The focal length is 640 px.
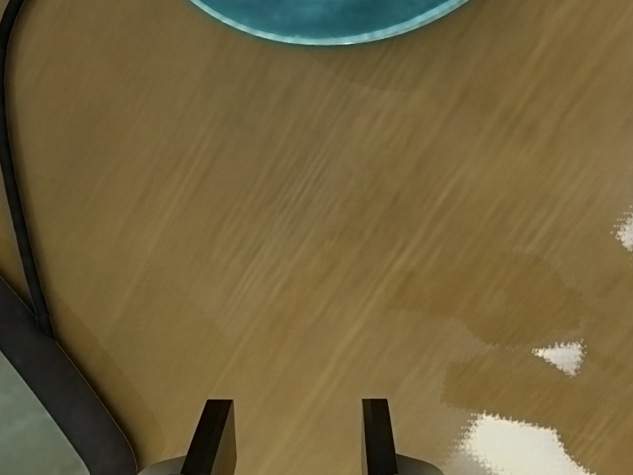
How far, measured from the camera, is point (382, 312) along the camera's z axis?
0.944 ft

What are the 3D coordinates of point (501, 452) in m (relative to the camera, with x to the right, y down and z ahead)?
(0.081, 0.093, 0.276)

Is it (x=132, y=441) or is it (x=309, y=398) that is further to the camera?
(x=132, y=441)

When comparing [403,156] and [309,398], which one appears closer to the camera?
[403,156]

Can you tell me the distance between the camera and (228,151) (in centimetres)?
30.5

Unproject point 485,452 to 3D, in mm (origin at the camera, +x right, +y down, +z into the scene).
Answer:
(74, 94, 278)

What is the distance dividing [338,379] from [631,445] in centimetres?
12.6

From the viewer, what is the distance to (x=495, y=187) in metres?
0.266

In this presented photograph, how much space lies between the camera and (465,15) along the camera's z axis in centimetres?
26.3

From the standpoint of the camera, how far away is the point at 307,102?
0.290 m

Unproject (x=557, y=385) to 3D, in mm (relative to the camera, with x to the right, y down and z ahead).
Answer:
(101, 62, 265)

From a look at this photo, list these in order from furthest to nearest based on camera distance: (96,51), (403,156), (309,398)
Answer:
(96,51) → (309,398) → (403,156)

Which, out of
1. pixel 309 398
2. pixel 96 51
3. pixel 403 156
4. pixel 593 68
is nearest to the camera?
pixel 593 68

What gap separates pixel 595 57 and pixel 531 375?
13.3 cm

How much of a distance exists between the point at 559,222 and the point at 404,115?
0.079m

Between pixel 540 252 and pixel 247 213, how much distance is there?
13.4 centimetres

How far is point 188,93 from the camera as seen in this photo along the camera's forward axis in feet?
1.015

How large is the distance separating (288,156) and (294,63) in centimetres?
4.2

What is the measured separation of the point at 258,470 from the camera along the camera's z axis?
317 mm

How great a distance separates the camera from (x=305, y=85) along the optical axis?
28.9 centimetres

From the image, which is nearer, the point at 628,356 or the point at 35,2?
the point at 628,356

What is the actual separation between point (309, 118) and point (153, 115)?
0.082 meters

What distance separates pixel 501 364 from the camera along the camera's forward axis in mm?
272
